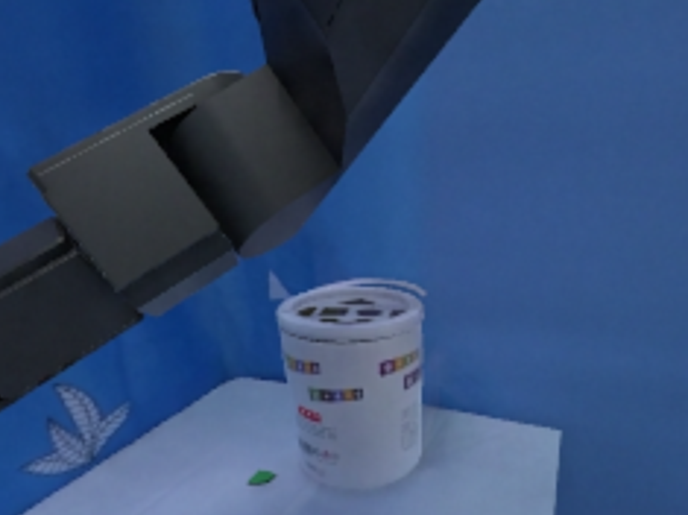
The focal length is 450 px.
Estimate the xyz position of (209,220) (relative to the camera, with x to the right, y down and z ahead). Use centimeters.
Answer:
(-8.5, -1.7, 32.6)

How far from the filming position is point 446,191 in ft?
2.073

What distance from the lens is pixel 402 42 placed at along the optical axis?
222 millimetres

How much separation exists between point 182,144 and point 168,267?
0.086 metres

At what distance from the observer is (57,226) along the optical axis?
0.328 metres

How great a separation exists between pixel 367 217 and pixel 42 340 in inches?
17.74

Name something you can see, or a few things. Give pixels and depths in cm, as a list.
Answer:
- white toy bucket [382, 446]: 50.6 cm
- white shape sorter [294, 323]: 50.6 cm

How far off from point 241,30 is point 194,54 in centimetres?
9.0

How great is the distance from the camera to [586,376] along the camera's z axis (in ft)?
1.910

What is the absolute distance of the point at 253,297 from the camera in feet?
2.686

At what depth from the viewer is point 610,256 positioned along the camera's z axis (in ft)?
1.799

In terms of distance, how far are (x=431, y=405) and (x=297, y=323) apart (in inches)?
12.89

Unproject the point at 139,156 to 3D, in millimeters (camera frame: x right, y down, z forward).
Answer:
(-127, -57, 330)

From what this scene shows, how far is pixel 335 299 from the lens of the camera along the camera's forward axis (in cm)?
62.3

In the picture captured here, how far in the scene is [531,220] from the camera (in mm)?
587
